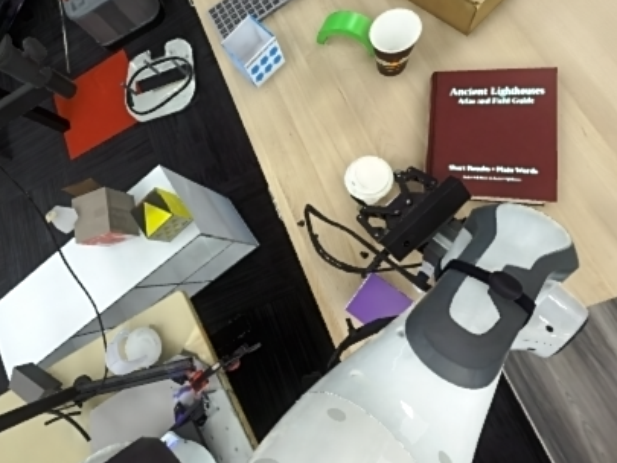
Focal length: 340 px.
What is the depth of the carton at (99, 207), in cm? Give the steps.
True size: about 19.8 cm
Endpoints: (85, 245), (108, 187)
Size in the image = sqrt((108 - 85)^2 + (245 - 187)^2) = 62 px
Depth = focal length * true size / size in the image = 340 * 19.8 / 62 = 108.6 cm
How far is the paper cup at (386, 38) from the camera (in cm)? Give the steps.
True size: about 9.1 cm
Endpoints: (370, 31), (412, 49)
Size in the image = sqrt((412 - 370)^2 + (49 - 31)^2) = 46 px
Depth = focal length * true size / size in the image = 340 * 9.1 / 46 = 67.3 cm
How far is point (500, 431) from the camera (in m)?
1.24
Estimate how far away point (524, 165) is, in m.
0.57
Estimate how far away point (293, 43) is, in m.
0.80
